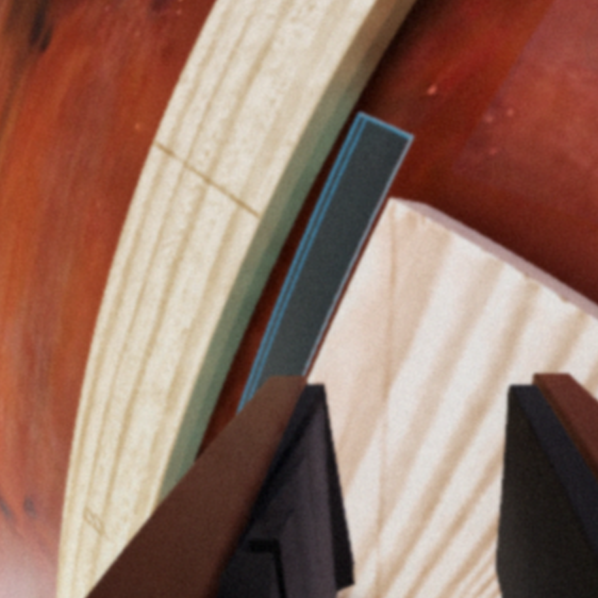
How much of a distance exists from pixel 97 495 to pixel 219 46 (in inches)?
6.09

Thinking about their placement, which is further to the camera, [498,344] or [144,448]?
[144,448]

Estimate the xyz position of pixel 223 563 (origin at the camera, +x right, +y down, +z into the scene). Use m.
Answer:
(-0.005, 0.015, 0.030)

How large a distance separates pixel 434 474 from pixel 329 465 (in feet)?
0.21

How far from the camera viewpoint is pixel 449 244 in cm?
10.7

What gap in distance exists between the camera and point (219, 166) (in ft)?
0.45

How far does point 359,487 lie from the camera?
0.12 metres

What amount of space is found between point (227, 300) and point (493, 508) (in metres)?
0.08

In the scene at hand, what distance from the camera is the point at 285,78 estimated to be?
12.5 centimetres

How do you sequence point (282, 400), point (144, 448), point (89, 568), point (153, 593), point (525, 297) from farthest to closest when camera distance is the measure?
point (89, 568) → point (144, 448) → point (525, 297) → point (282, 400) → point (153, 593)

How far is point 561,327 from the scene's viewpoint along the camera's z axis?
0.312ft

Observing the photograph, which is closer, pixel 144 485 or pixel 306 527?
pixel 306 527

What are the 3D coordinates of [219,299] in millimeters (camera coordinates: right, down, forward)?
(-20, 0, 141)

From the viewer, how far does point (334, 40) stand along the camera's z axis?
0.12 meters

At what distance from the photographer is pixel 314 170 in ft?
0.45

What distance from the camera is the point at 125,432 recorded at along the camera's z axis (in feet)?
0.57
